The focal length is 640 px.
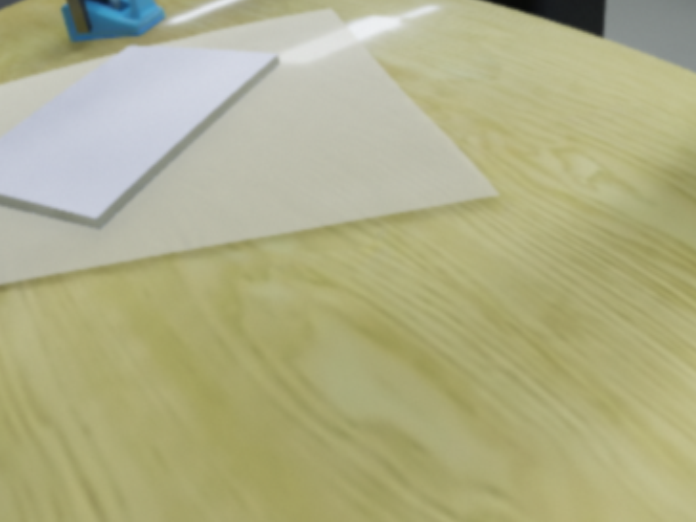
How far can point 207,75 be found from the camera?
43.6cm

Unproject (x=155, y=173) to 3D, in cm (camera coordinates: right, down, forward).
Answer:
(-11.0, -5.1, 35.2)

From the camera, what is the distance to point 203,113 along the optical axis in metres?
0.391

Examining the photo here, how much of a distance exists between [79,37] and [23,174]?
0.304 metres

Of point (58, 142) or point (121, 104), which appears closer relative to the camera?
point (58, 142)

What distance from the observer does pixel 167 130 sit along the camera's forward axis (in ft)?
1.239

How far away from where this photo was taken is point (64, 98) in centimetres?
43.3

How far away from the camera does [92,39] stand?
0.586 m

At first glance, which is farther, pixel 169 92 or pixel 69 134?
pixel 169 92

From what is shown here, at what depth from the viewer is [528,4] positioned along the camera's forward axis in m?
0.593

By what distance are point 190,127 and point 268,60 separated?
0.335ft

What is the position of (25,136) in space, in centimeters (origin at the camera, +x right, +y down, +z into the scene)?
(-22.0, -8.8, 39.2)

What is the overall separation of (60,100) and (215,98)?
129mm

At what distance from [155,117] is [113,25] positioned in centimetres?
24.9

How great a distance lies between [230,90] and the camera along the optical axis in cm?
41.3

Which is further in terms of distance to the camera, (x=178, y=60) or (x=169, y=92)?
(x=178, y=60)

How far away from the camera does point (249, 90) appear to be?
0.428 metres

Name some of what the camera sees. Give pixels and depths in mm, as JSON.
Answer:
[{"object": "white book", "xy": [163, 102], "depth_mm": 409}, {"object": "blue tape dispenser", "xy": [129, 14], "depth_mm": 575}]
